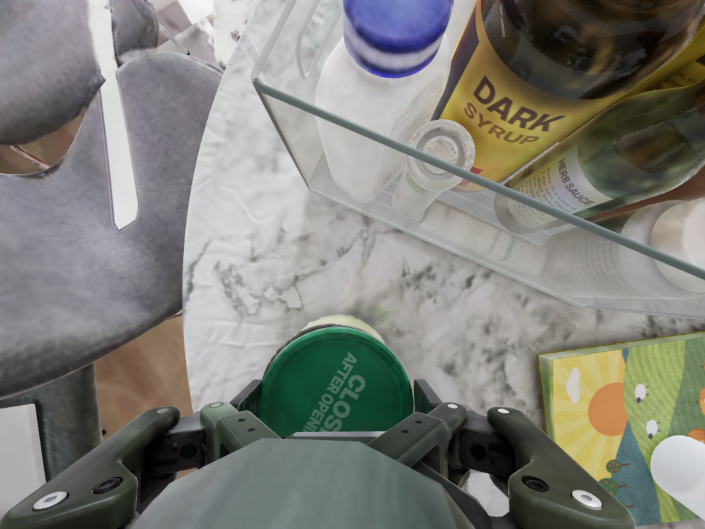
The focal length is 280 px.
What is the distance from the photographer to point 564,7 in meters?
0.093

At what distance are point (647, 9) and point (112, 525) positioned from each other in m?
0.210

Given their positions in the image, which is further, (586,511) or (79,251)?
(79,251)

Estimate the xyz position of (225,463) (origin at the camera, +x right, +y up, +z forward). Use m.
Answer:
(-0.020, -0.032, 0.045)

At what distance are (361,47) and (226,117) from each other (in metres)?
0.186

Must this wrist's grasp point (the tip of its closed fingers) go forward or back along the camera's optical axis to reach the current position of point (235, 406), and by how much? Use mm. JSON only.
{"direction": "back", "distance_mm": 49}

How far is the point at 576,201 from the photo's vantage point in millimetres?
154

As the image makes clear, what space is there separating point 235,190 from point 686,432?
1.292ft

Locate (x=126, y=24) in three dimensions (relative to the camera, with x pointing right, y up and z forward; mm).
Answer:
(-436, 462, 540)

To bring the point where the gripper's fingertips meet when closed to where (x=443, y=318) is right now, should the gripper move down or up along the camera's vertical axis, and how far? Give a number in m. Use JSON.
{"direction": "up", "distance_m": 0.034}

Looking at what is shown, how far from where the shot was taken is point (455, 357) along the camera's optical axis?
223 mm

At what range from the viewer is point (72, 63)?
542 millimetres

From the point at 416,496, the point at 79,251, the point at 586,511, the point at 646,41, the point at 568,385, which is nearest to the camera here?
the point at 416,496

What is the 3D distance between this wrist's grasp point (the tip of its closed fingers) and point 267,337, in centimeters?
8.1

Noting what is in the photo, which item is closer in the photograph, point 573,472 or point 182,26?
point 573,472

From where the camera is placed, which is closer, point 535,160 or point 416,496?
point 416,496

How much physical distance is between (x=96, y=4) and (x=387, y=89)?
801 mm

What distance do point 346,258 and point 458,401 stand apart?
0.469 feet

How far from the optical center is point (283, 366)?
0.516 ft

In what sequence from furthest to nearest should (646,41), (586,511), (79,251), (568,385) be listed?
1. (79,251)
2. (568,385)
3. (646,41)
4. (586,511)

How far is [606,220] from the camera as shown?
0.173 metres

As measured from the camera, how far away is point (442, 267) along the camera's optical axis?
229 mm

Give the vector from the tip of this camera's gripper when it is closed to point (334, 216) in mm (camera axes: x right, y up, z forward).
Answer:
(-7, 117, 59)

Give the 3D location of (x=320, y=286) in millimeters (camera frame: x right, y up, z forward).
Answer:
(-26, -18, 228)

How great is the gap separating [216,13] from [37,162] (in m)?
0.633

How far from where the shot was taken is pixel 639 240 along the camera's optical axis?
14.4 cm

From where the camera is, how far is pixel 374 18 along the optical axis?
0.309ft
